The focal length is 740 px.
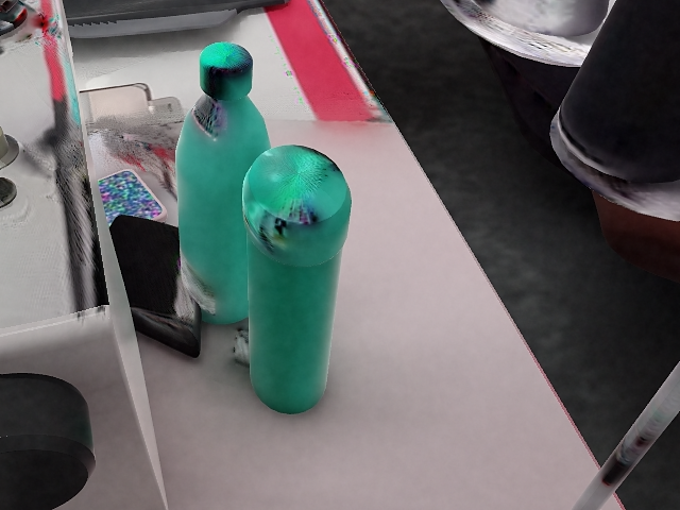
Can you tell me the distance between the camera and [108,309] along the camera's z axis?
1.087 ft

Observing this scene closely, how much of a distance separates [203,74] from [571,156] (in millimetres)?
249

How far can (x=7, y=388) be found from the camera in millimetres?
323

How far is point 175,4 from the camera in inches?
36.04

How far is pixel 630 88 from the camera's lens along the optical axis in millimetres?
259

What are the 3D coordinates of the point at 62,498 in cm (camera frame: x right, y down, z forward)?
(-13.1, 11.5, 35.0)

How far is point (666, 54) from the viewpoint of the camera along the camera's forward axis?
24.7cm

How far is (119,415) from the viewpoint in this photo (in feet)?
1.254

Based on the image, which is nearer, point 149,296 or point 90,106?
point 149,296

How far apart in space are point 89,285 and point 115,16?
2.089ft

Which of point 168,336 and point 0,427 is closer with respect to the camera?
point 0,427

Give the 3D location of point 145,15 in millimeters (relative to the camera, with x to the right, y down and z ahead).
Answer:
(-232, -286, 885)

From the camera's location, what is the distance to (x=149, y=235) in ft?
2.063

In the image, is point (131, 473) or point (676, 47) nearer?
point (676, 47)

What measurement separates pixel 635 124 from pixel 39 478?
11.33 inches

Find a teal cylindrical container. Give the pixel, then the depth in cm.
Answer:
(292,380), 52.4 cm

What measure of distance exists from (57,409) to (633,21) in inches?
11.01

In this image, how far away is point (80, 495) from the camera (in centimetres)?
42.7
